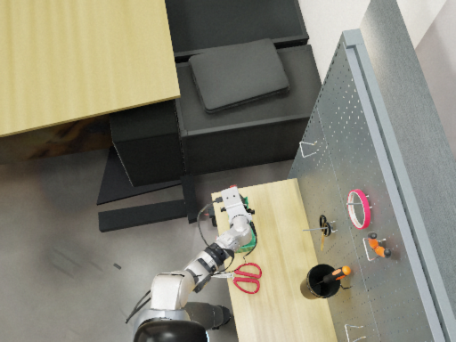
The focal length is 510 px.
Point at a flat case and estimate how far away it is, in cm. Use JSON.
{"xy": [233, 73], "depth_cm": 195.1}
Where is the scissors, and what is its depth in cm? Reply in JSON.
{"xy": [327, 224], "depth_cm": 135.0}
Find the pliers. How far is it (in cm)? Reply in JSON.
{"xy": [374, 246], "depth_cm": 100.4}
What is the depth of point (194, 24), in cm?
208.7
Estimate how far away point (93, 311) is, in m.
2.14
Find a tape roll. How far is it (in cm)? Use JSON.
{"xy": [350, 194], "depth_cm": 111.7}
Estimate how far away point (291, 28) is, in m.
2.09
